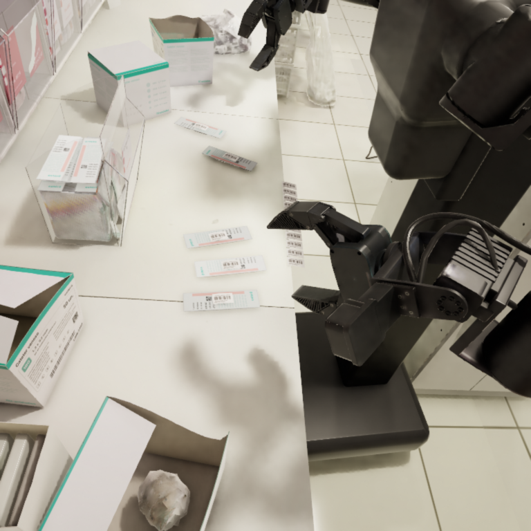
What depth does the camera see the clear plastic bin at (95, 205) at? 27.1 inches
The clear plastic bin at (95, 205): how wide? 6.8 inches
Depth reading at the wrapped catheter at (243, 301)? 27.8 inches
Work out how far the white box at (181, 50) is from the camera's viewpoint. 43.5 inches
From end to end, how long is the clear plastic bin at (95, 205)? 11.2 inches
